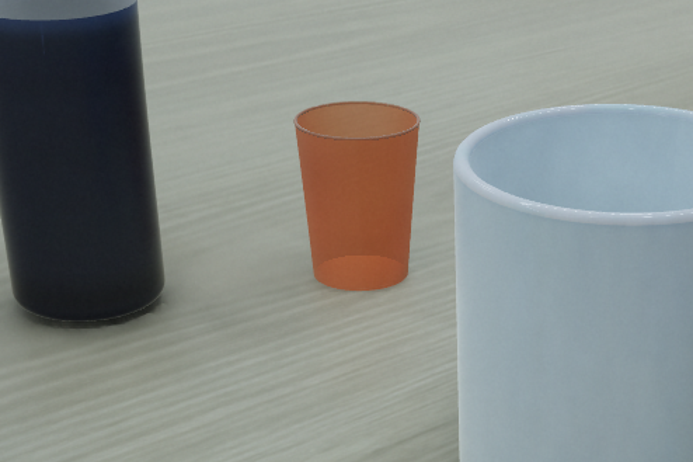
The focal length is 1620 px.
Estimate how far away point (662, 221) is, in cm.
34.4
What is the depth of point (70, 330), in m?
0.495
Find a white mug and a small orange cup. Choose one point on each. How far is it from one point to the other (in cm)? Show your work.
White mug: pixel (567, 437), depth ≈ 37.0 cm
Small orange cup: pixel (357, 142), depth ≈ 49.9 cm
Difference in the image plane ≈ 10.9 cm
Depth difference = 49.9 − 37.0 = 12.9 cm
Straight-line distance = √(difference in the image plane² + depth difference²) = √(10.9² + 12.9²) = 16.9 cm
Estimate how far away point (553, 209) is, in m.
0.347
